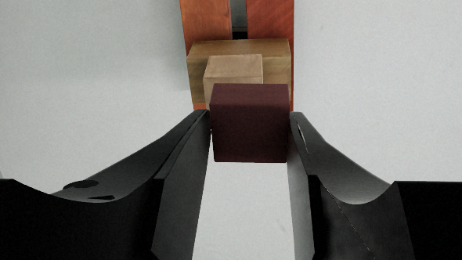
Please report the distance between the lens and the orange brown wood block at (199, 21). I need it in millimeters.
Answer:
I'd estimate 233 mm.
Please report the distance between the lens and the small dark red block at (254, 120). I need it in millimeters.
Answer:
I'd estimate 140 mm.
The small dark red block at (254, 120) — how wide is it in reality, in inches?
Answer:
About 1.1 in.
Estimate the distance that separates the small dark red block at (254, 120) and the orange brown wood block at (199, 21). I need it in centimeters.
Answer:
That's roughly 11.3 cm.
